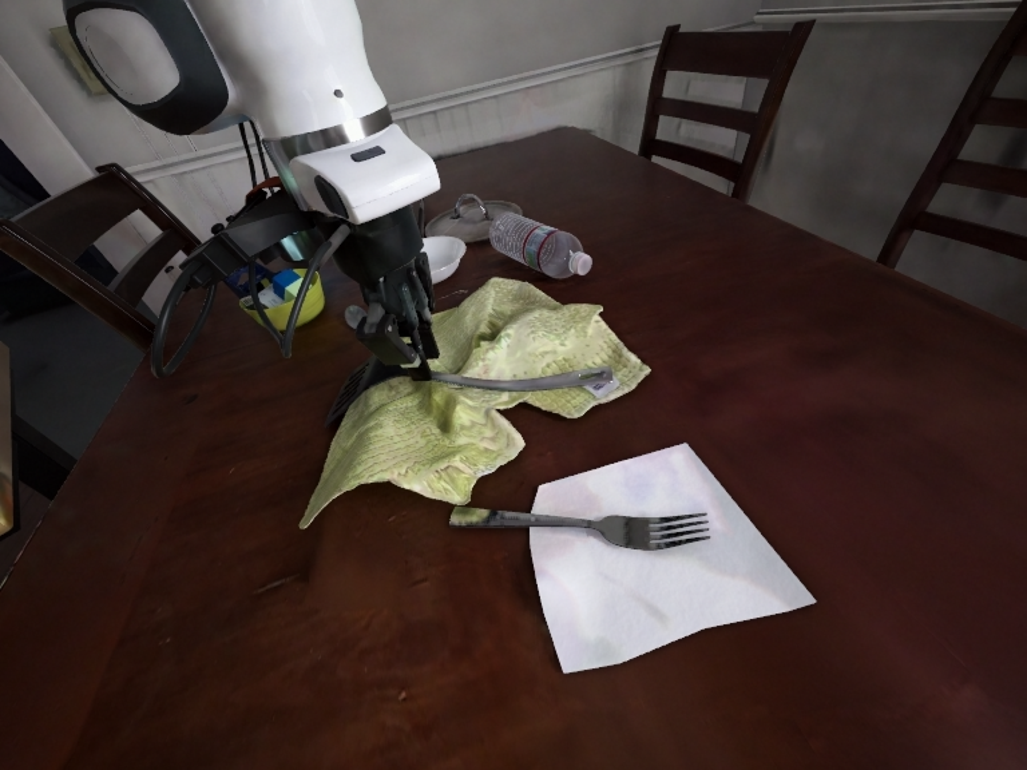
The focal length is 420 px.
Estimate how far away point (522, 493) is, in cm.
36.9
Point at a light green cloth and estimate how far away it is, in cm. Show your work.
Position in the image: (512, 332)
Opposite edges: (307, 506), (600, 305)
Size in the image = √((600 - 307)² + (506 - 305)²) = 355 px
Actual size ≈ 37.5 cm
Depth = focal length × actual size / size in the image = 420 × 37.5 / 355 = 44.4 cm
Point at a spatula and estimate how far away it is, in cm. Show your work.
Position in the image: (439, 376)
Opposite edges: (437, 382), (612, 377)
Size in the image = √((612 - 437)² + (382 - 377)²) = 175 px
Actual size ≈ 18.3 cm
Depth = focal length × actual size / size in the image = 420 × 18.3 / 175 = 43.9 cm
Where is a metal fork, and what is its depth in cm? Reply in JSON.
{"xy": [460, 516], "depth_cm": 35.7}
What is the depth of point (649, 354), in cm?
47.2
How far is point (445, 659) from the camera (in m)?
0.28
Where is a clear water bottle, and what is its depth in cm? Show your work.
Position in the image: (528, 242)
Opposite edges: (526, 264), (542, 223)
Size in the image = √((542 - 526)² + (264 - 223)²) = 44 px
Actual size ≈ 6.2 cm
Depth = focal length × actual size / size in the image = 420 × 6.2 / 44 = 59.2 cm
